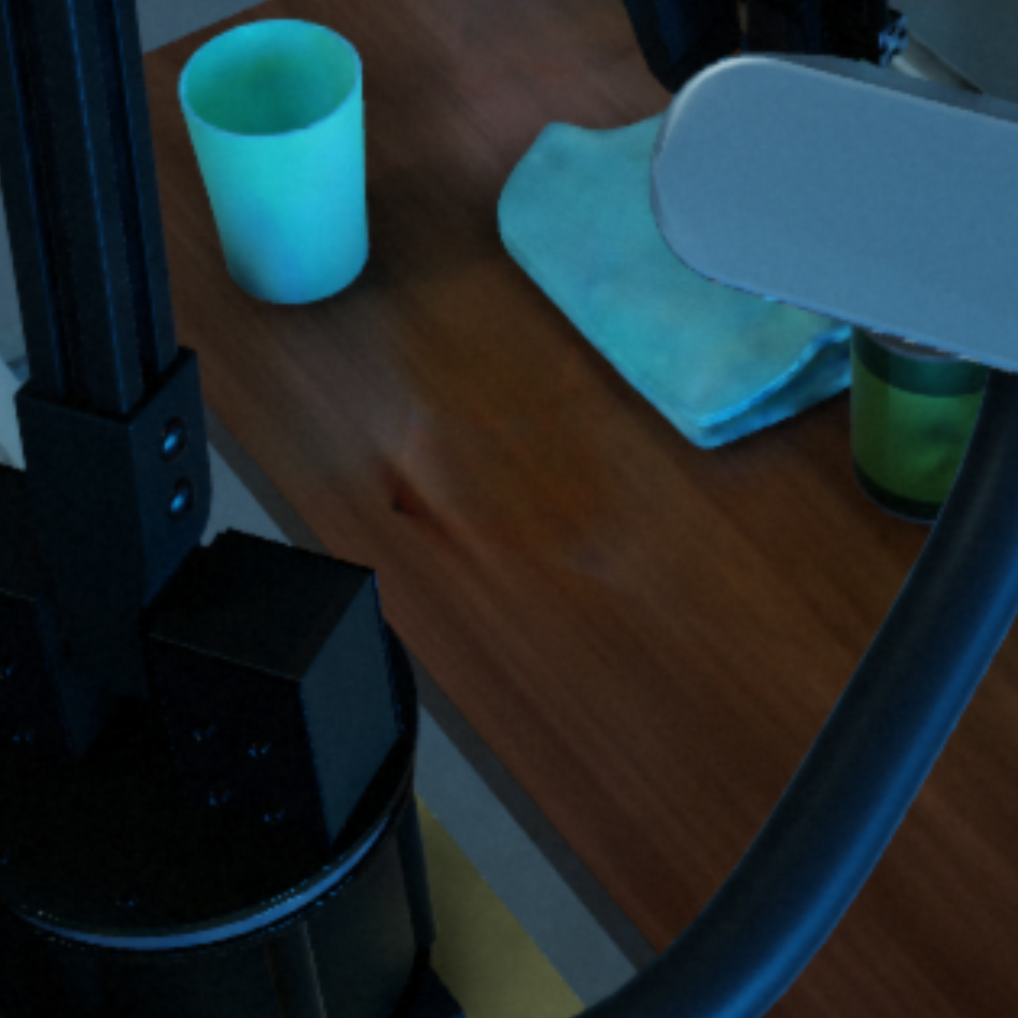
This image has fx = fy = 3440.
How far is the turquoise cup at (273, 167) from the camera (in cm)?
93.6
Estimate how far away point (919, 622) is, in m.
0.359
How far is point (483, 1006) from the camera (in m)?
0.723
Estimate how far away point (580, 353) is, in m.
0.925
